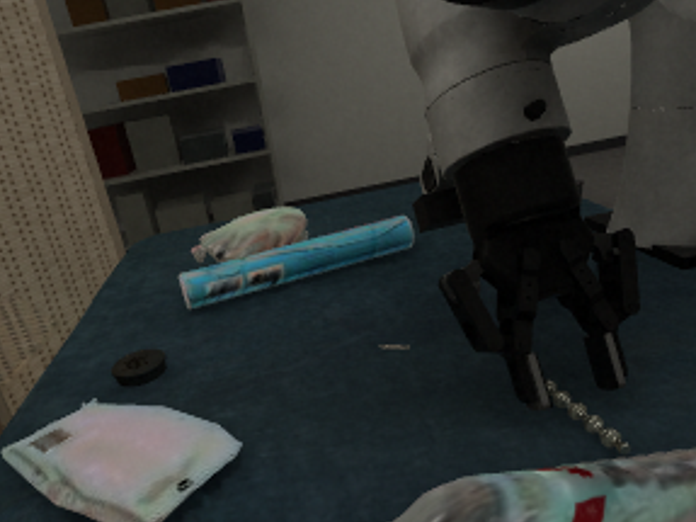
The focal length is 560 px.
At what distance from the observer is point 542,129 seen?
1.207 ft

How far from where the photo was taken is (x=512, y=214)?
36.8 cm

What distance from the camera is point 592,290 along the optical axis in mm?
381

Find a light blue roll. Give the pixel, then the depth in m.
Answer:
[200,287], 0.646 m

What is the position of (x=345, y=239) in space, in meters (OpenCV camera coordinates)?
(-0.006, -0.025, 0.709)

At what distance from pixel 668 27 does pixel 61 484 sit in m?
0.65

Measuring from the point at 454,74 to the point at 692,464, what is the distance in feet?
0.86

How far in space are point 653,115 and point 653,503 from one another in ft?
1.55

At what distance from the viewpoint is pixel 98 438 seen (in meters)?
0.38

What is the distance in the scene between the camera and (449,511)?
0.801ft

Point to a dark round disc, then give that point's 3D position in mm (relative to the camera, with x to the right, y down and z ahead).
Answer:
[151, 365], at (-189, 100, 511)

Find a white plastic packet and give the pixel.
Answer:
[93,443]

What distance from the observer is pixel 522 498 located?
0.793 feet

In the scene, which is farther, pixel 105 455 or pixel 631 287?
pixel 631 287

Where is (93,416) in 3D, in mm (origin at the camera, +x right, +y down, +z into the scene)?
(-204, 125, 421)

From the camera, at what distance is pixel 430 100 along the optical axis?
0.40 metres

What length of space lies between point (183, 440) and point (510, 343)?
0.23m

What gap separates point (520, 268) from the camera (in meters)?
0.38

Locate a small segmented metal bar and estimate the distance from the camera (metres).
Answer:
(592, 426), 0.366 metres

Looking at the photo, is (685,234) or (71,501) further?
(685,234)

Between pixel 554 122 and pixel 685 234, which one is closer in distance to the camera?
pixel 554 122
